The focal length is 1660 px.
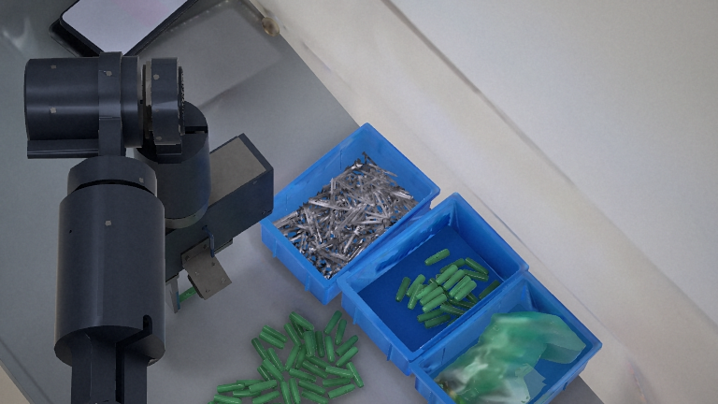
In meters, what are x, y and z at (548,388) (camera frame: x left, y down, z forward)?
(-0.164, 0.162, 1.437)

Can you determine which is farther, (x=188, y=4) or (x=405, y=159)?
(x=188, y=4)

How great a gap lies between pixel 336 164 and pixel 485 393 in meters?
0.263

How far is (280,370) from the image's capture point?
1430mm

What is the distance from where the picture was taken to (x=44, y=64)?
45.85 inches

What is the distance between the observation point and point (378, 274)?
1.479m

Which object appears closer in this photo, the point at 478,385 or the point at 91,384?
the point at 91,384

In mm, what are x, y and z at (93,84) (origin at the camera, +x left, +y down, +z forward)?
(185, -82, 1156)

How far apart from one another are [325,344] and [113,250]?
1.291 ft

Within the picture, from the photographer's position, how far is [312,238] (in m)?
1.485

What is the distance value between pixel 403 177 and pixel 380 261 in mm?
93

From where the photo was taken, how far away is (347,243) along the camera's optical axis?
1.486m

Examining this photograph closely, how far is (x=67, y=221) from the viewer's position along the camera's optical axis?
3.638ft

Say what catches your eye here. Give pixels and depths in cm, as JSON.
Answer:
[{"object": "black phone", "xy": [66, 37], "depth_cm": 159.2}]

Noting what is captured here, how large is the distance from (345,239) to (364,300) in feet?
0.188

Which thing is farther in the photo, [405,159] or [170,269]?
[405,159]

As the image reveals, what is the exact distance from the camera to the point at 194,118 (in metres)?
1.231

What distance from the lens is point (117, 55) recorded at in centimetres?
117.1
